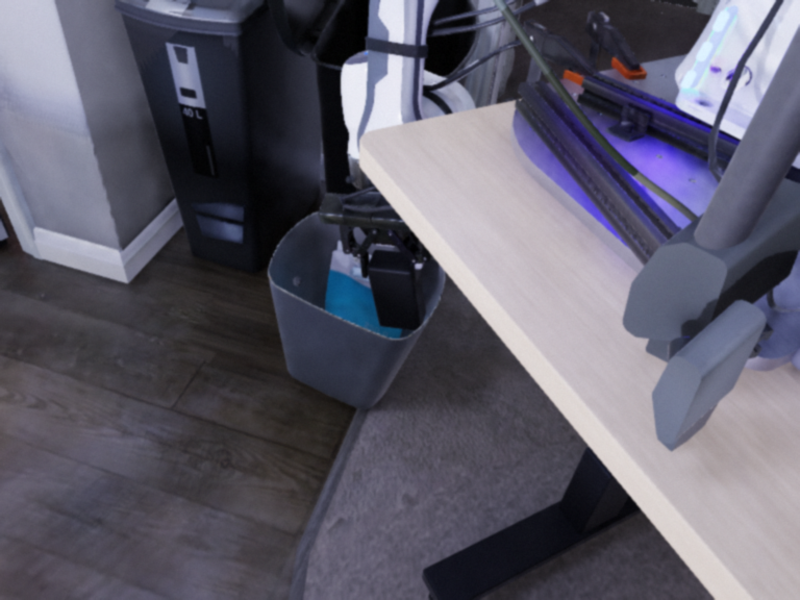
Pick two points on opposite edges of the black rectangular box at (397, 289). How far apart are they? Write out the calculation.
Physical size ≈ 8.4 cm
Endpoints: (372, 293), (422, 286)
Apparent size = √((422 − 372)² + (293 − 286)²) = 50 px
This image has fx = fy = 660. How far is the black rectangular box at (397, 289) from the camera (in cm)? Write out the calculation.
Distance from the camera = focal length × physical size / apparent size = 660 × 8.4 / 50 = 110.9 cm
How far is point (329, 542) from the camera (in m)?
1.087
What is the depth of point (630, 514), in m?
1.079
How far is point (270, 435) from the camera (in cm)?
123.0
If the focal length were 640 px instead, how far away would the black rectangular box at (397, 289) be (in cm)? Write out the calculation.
Distance from the camera = focal length × physical size / apparent size = 640 × 8.4 / 50 = 107.5 cm
